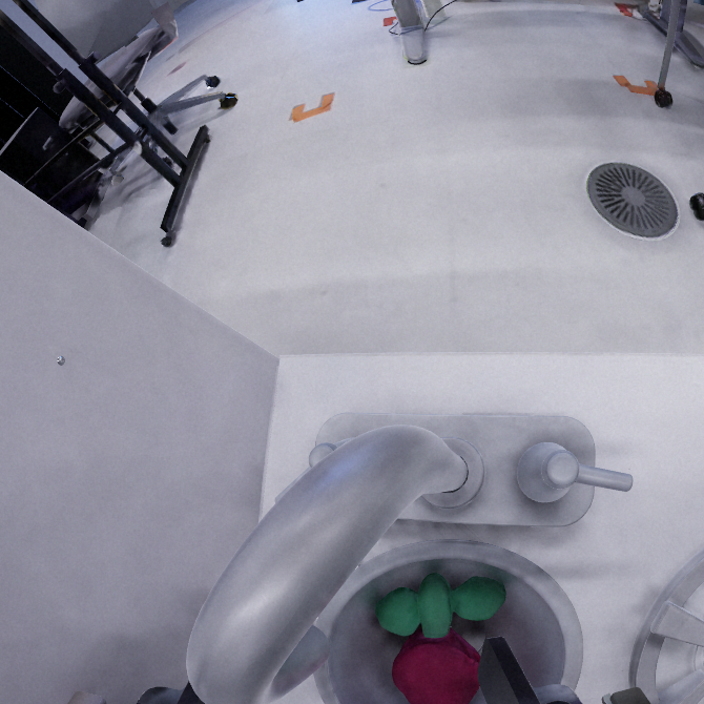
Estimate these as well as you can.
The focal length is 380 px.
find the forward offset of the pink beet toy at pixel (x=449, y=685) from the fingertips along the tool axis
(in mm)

59 mm.

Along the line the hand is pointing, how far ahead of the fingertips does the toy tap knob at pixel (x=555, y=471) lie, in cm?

1.1 cm.

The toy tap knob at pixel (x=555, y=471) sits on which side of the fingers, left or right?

Right.

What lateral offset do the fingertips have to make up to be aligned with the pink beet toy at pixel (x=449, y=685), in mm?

57 mm to the right.

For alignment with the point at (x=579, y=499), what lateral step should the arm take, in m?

0.112 m to the right.

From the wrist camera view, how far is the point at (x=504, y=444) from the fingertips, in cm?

12.0 cm.

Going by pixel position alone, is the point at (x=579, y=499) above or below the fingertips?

Above.

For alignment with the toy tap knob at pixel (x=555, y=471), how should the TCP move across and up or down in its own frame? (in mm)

74 mm to the right, then 62 mm up.

